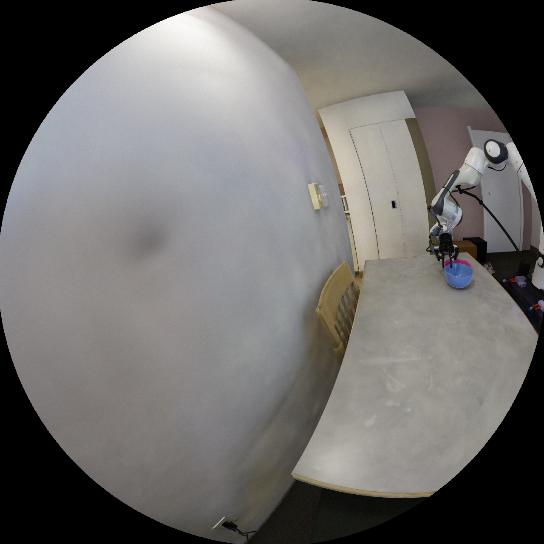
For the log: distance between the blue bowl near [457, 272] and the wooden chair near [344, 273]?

59 cm

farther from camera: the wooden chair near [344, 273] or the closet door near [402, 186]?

the closet door

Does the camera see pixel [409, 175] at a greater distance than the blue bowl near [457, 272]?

yes

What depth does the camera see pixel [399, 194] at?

180 cm

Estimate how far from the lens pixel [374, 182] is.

191 cm

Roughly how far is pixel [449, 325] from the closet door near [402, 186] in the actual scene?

205 cm

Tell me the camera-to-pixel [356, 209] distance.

218 cm

